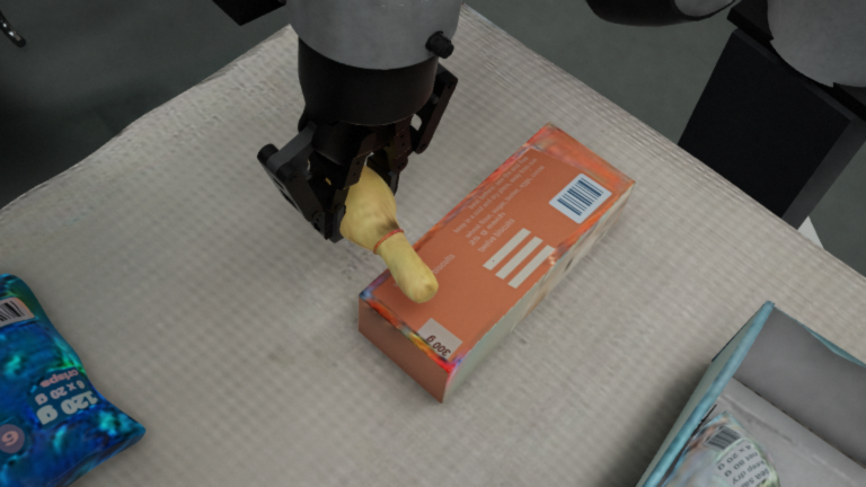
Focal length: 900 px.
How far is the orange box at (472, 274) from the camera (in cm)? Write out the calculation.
Real span ≈ 22.6 cm
Opposite edges: (391, 359), (591, 151)
Apparent span = sqrt((591 - 391)^2 + (359 - 151)^2) = 289 px
Depth = focal length * real span / apparent span = 900 * 22.6 / 289 = 70.4 cm
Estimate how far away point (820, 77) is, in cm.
82.5
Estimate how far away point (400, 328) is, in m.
0.60
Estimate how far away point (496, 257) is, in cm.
64.2
